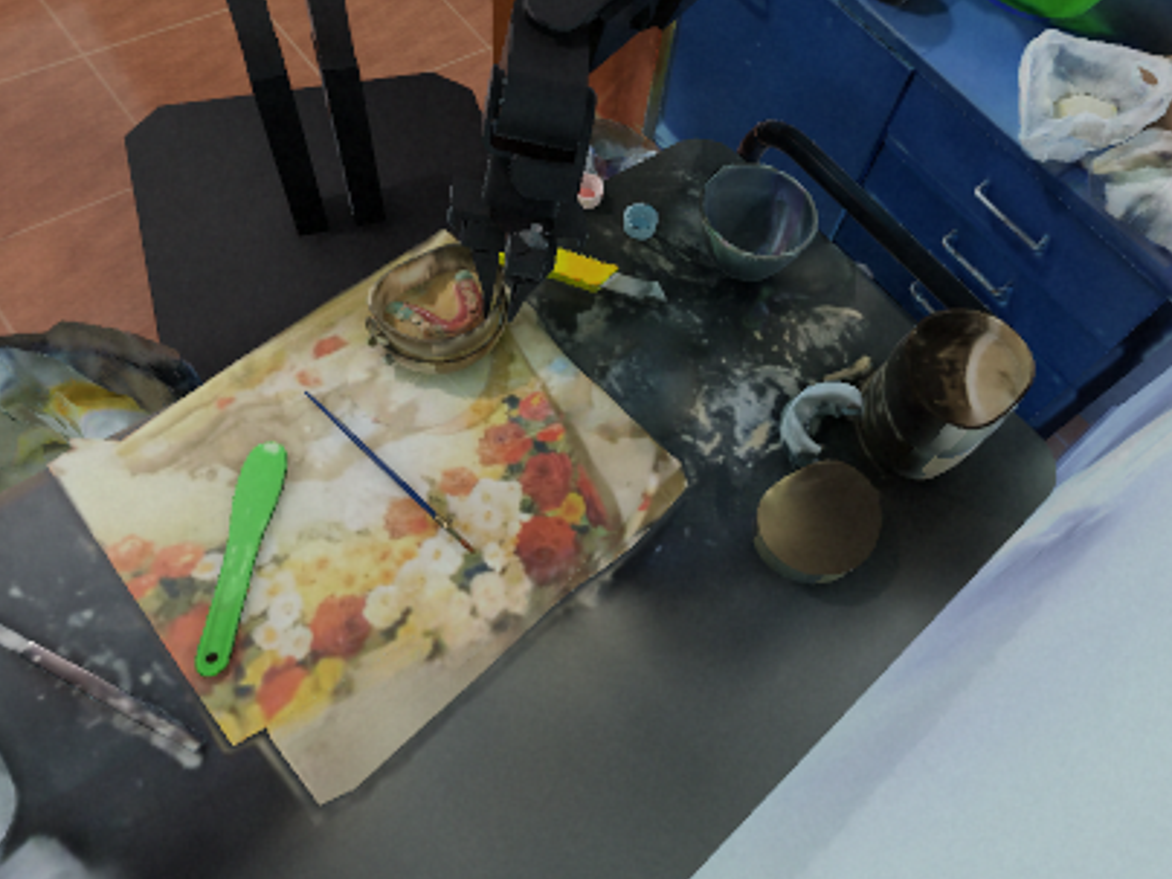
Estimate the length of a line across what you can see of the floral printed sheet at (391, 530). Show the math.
Actual size ≈ 31.3 cm
Opposite edges: (241, 358), (500, 655)
Size in the image = sqrt((500 - 241)^2 + (655 - 358)^2) = 394 px
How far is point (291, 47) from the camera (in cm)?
204.8
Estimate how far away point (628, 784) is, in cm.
61.1
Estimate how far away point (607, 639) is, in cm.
65.6
